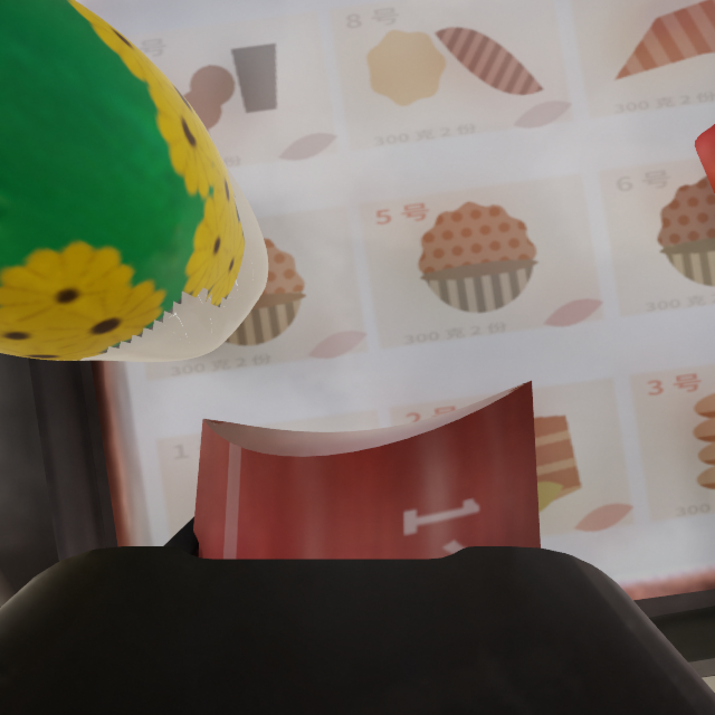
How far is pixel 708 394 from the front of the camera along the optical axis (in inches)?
8.07

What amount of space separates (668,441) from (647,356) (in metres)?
0.03

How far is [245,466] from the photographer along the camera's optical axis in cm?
11.9

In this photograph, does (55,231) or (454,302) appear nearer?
(55,231)

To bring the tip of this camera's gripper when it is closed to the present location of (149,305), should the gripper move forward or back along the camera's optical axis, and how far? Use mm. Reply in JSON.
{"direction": "back", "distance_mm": 41}

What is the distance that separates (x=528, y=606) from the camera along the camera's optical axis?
0.03 metres

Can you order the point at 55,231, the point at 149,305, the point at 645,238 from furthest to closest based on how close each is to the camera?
the point at 645,238 > the point at 149,305 > the point at 55,231

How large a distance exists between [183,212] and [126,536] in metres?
0.14

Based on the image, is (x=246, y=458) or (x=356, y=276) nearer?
(x=246, y=458)

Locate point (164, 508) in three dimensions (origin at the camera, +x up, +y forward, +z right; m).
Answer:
(-0.053, 0.207, -0.068)

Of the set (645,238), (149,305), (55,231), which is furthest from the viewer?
(645,238)

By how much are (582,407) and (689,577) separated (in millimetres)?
69

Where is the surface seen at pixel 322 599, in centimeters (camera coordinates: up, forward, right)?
(-1.4, 3.4, -0.2)

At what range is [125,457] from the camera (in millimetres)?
207

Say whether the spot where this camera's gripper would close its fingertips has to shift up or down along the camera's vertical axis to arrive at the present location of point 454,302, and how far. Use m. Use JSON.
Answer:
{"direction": "up", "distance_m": 0.063}

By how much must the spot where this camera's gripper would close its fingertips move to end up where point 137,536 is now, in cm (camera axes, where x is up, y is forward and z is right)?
(-1.9, 5.7, -7.4)

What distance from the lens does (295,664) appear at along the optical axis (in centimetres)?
2.8

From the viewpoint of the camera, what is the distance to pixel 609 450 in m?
0.20

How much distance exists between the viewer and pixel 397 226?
20.7 centimetres

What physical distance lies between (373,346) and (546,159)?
8.9 centimetres

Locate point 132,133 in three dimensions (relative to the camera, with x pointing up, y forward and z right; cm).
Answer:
(3.3, 8.8, -3.3)

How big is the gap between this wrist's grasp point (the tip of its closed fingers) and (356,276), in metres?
0.09

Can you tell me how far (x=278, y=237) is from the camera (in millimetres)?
208

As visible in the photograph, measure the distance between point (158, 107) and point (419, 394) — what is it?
0.440ft

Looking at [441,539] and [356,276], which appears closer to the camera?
[441,539]

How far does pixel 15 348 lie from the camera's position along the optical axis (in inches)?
4.02
